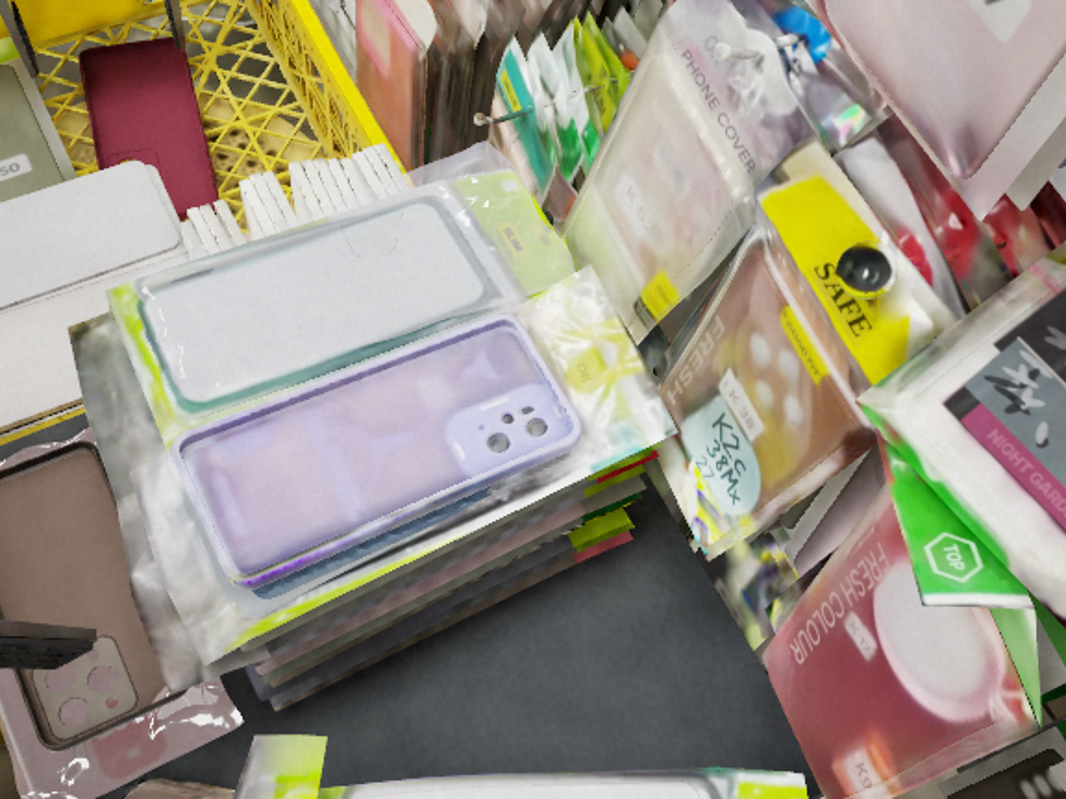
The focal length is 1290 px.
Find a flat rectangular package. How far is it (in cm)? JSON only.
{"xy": [341, 272], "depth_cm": 65.4}
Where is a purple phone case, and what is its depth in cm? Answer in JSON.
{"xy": [358, 455], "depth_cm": 59.4}
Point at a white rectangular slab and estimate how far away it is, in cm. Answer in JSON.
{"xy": [32, 267], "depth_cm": 78.6}
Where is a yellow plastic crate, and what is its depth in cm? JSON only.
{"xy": [361, 121], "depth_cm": 88.3}
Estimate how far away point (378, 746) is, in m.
0.680
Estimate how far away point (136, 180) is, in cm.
82.4
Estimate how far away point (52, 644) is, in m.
0.413
